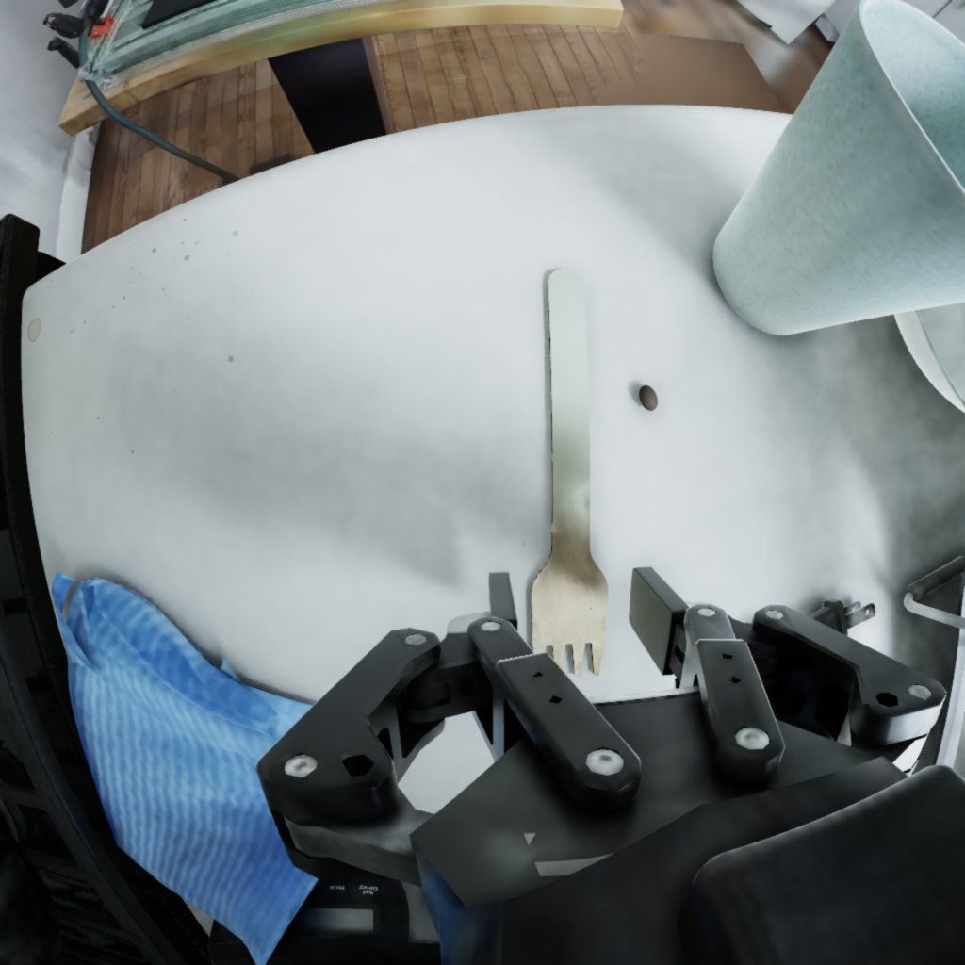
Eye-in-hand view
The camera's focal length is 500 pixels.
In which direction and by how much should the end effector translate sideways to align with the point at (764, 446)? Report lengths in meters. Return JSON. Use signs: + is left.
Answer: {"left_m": -0.087}
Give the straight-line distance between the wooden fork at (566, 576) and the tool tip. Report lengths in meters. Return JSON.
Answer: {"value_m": 0.014}
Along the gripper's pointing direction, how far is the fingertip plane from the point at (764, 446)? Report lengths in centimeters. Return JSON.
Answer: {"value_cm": 2.6}
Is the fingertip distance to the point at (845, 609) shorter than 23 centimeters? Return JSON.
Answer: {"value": true}
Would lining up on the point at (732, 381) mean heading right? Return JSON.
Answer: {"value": true}
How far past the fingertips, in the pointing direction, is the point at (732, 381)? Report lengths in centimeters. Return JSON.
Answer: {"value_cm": 3.0}
